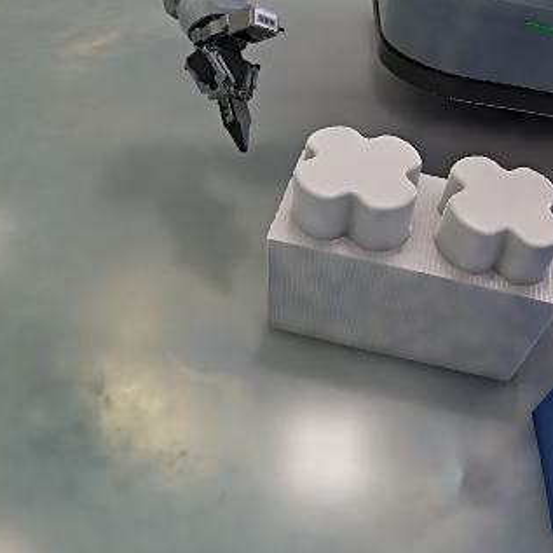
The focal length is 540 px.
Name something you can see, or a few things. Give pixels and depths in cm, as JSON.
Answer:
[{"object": "white block", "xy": [482, 250], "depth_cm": 47.4}]

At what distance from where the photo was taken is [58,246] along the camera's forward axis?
725 millimetres

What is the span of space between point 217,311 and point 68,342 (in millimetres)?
187

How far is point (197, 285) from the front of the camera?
26.88 inches

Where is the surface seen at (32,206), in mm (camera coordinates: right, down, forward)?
(-377, -109, 779)

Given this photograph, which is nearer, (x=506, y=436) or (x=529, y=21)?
(x=506, y=436)

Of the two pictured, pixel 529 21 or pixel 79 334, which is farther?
pixel 529 21

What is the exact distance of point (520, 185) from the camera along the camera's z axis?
0.50 meters

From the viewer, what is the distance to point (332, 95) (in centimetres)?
96.9

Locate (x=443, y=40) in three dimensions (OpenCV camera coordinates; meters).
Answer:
(0.269, -0.384, 0.798)

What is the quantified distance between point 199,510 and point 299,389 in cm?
17.2

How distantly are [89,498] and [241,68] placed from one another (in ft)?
1.63

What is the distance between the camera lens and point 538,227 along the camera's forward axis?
0.47 metres

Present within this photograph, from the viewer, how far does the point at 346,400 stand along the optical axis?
1.909 ft

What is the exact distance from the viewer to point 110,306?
2.168ft

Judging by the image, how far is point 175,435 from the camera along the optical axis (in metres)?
0.55

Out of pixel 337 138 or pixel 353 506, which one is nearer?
pixel 353 506

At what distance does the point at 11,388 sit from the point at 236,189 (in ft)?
1.39
